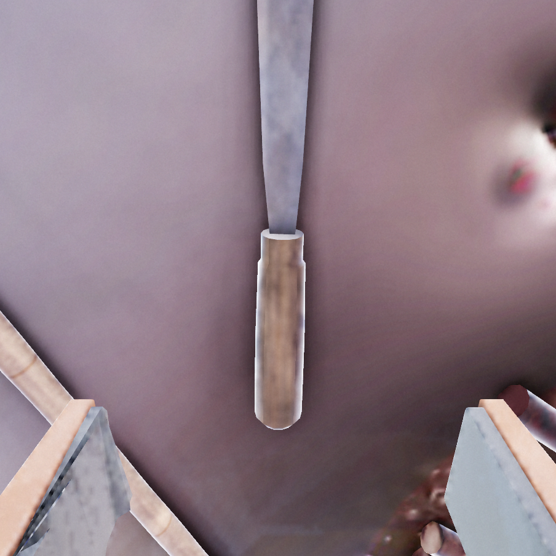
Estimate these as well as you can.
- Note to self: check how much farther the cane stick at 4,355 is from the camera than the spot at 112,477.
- It's 165mm farther away.
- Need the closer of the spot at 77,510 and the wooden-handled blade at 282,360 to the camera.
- The spot at 77,510 is in front.
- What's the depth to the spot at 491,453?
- Somewhere near 72mm.
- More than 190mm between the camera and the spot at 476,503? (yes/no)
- No
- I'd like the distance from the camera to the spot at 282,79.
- 196mm.
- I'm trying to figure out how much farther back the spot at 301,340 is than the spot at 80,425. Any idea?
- 166mm more distance.
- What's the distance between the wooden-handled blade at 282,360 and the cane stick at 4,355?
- Somewhere around 159mm.
